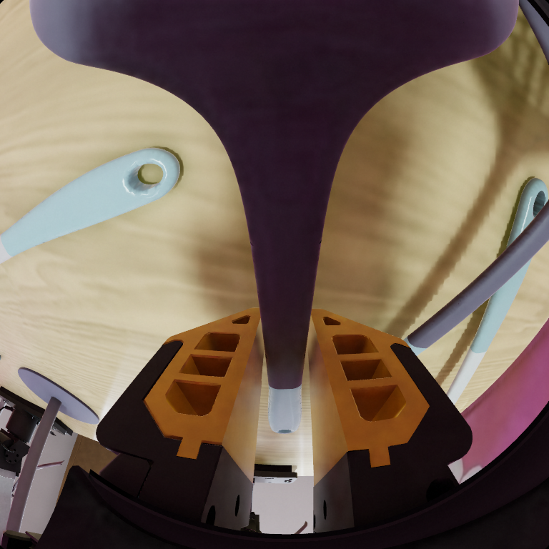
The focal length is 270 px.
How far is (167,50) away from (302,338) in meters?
0.074

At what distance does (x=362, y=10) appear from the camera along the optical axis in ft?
0.056

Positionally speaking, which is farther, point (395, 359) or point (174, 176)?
point (174, 176)

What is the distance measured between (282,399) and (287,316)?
0.078m

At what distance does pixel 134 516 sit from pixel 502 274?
0.387ft

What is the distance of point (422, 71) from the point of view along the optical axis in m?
0.024

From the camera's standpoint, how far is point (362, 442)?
37 mm

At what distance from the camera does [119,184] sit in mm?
87

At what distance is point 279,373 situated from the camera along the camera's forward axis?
9.6 cm

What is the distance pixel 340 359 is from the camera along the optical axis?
0.062 m

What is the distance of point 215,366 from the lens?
67 millimetres

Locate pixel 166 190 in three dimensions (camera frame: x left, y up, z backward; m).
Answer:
(0.041, 0.032, -0.093)

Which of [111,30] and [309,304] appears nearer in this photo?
[111,30]

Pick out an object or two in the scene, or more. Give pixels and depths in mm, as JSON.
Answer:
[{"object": "dark grey skimmer", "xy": [499, 277], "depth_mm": 77}, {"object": "dark grey utensil rack", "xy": [34, 382], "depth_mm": 242}]

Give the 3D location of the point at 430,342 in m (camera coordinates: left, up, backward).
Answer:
(-0.079, -0.034, -0.115)

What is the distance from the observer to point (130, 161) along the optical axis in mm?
83

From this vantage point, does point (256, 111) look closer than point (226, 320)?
Yes
